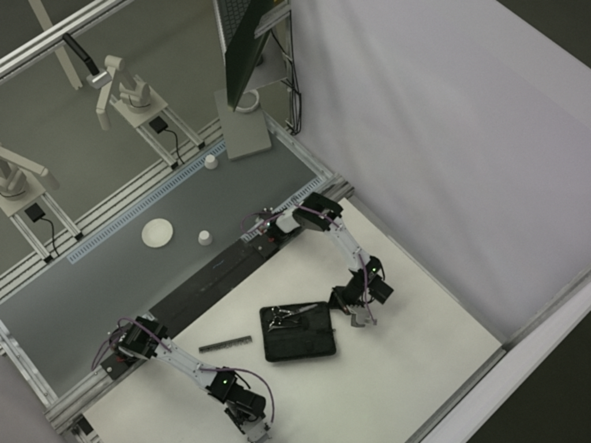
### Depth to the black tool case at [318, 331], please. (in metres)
2.09 m.

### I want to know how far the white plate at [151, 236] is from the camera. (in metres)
2.25 m.

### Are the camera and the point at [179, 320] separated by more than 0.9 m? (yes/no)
Yes.

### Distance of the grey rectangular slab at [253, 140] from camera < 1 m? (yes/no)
No.

